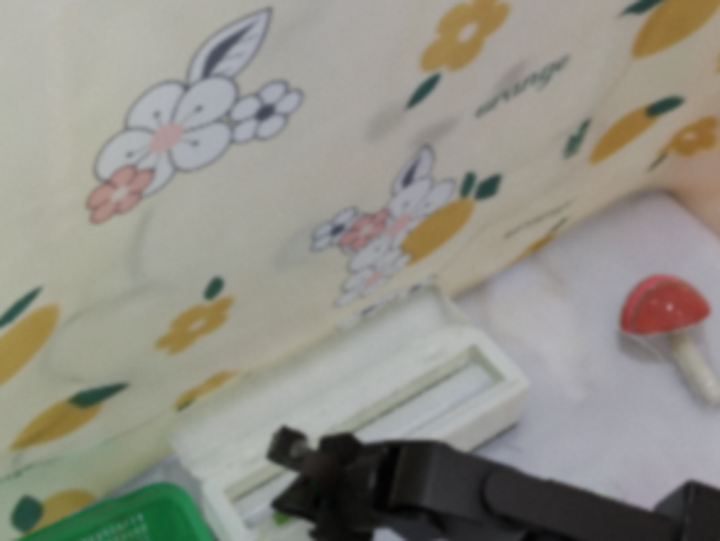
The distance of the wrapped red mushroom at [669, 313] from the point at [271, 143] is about 63.5 cm.
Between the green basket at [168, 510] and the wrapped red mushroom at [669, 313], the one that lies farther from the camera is the wrapped red mushroom.
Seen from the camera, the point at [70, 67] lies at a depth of 56.3 cm.
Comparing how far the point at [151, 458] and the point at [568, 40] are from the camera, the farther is the point at [151, 458].
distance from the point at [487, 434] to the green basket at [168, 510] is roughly 34.9 cm
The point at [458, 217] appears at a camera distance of 105.6 cm.
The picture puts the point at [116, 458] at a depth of 113.4 cm.
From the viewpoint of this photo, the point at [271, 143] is 74.8 cm away.
